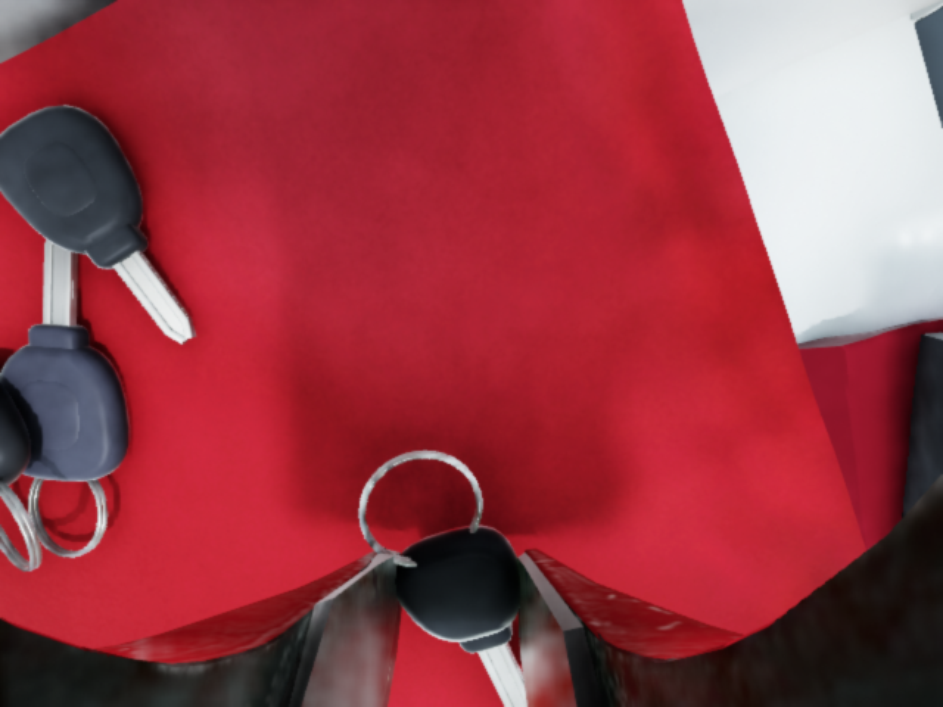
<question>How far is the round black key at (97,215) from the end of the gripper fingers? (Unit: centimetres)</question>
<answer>10.7</answer>
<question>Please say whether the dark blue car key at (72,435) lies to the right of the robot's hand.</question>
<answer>no</answer>
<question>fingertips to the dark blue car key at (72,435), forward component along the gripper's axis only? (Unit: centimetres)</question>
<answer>2.2</answer>
